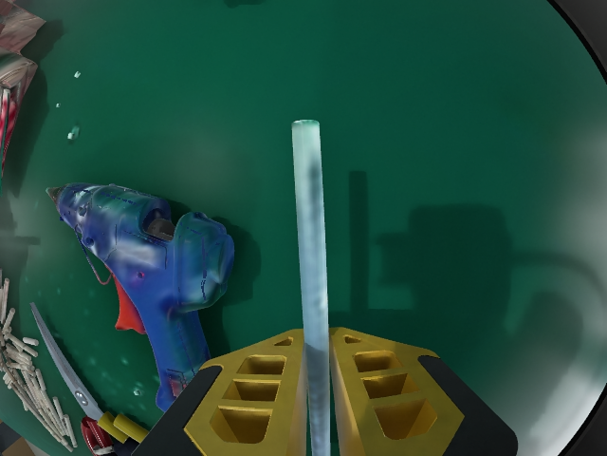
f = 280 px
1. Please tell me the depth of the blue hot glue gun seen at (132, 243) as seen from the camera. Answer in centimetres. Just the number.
9.3
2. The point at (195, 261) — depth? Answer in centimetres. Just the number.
9.3
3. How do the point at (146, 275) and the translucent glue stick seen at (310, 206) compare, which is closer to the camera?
translucent glue stick seen at (310, 206)
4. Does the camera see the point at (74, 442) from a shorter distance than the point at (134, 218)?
No.
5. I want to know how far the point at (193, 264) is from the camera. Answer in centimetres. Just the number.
9.3
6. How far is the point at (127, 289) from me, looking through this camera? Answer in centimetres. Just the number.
9.7
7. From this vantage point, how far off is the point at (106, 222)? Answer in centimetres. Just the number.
9.3
